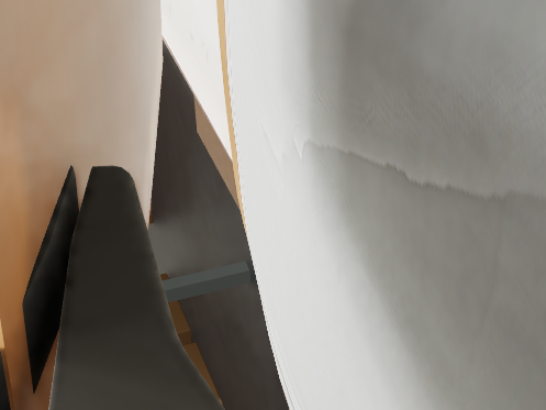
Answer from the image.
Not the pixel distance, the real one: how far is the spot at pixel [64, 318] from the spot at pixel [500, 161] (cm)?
9.2 cm

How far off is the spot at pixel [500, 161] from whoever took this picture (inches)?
6.6 in

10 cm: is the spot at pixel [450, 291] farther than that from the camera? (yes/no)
yes

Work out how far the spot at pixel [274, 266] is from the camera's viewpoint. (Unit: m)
0.309 m

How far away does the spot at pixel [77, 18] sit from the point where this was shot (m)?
0.118 m

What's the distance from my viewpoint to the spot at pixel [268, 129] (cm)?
28.1 cm

